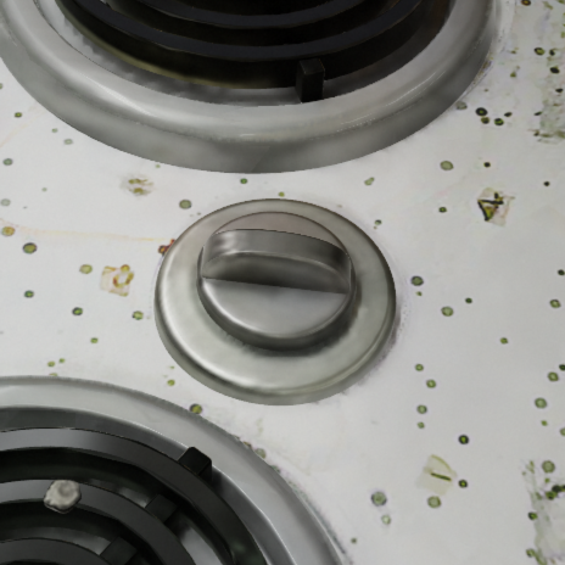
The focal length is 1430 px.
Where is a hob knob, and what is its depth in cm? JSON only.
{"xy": [283, 296], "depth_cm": 30.5}
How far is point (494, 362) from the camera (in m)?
0.313
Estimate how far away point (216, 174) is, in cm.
34.0
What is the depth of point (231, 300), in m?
0.303
